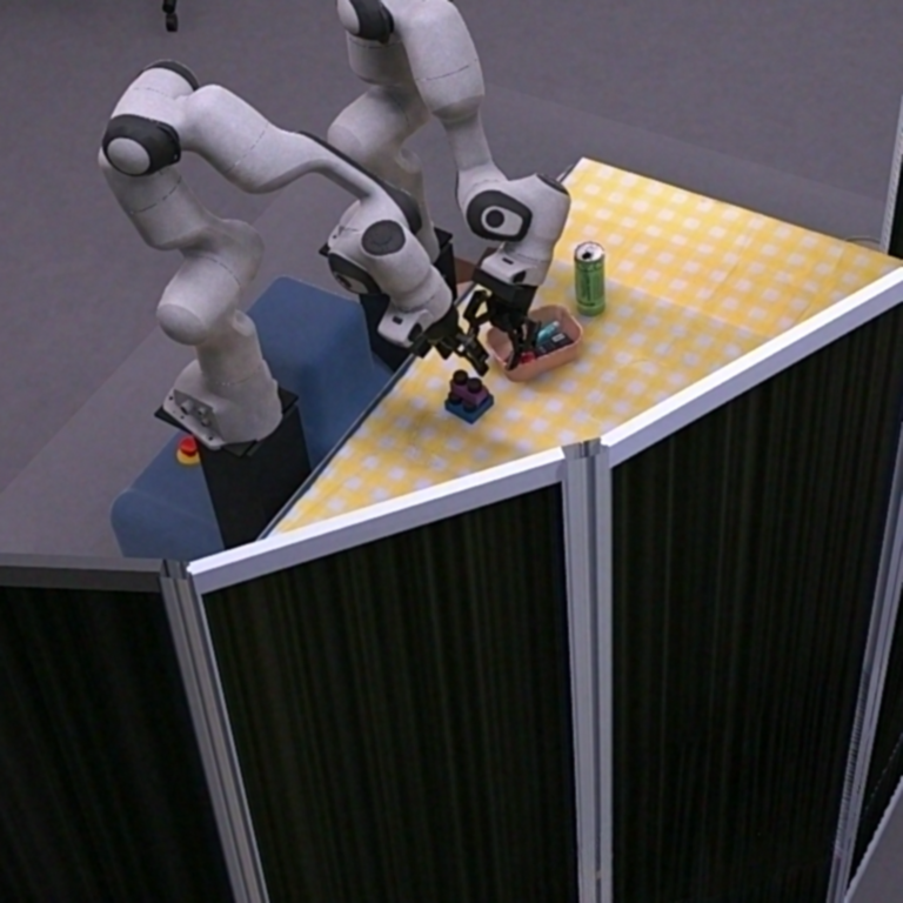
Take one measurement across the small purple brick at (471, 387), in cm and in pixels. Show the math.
Real span ≈ 6.9 cm
Endpoints: (452, 377), (486, 396)
Span in the image = sqrt((486 - 452)^2 + (396 - 377)^2) = 39 px
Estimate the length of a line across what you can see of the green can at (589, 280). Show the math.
Real span ≈ 14.8 cm
Endpoints: (589, 241), (590, 317)
Span in the image = sqrt((590 - 589)^2 + (317 - 241)^2) = 76 px
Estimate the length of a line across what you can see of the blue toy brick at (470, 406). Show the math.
Real span ≈ 8.6 cm
Endpoints: (444, 408), (492, 405)
Span in the image = sqrt((492 - 444)^2 + (408 - 405)^2) = 48 px
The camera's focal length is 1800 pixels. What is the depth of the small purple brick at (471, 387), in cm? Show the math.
Distance = focal length * real span / span in the image = 1800 * 6.9 / 39 = 318.5 cm
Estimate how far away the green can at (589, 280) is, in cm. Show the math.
Distance = focal length * real span / span in the image = 1800 * 14.8 / 76 = 350.5 cm
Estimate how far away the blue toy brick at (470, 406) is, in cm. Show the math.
Distance = focal length * real span / span in the image = 1800 * 8.6 / 48 = 322.5 cm
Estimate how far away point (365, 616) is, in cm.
195.9
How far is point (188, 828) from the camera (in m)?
2.23
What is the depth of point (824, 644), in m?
2.50
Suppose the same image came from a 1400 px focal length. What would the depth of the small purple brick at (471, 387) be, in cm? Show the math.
Distance = focal length * real span / span in the image = 1400 * 6.9 / 39 = 247.7 cm
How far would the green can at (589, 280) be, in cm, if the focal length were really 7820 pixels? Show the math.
Distance = focal length * real span / span in the image = 7820 * 14.8 / 76 = 1522.8 cm
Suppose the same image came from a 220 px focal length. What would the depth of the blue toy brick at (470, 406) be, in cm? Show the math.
Distance = focal length * real span / span in the image = 220 * 8.6 / 48 = 39.4 cm
